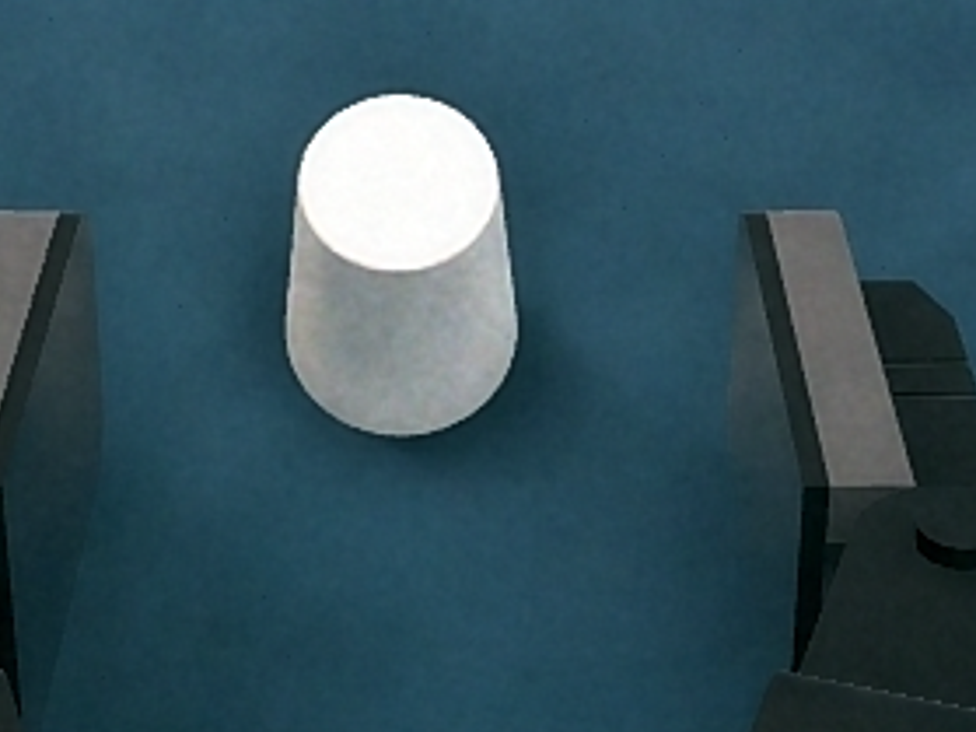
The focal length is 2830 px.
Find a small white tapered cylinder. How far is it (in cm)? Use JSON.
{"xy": [369, 288], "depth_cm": 21.5}
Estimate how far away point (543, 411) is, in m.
0.236
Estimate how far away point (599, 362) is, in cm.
23.8
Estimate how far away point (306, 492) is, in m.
0.232
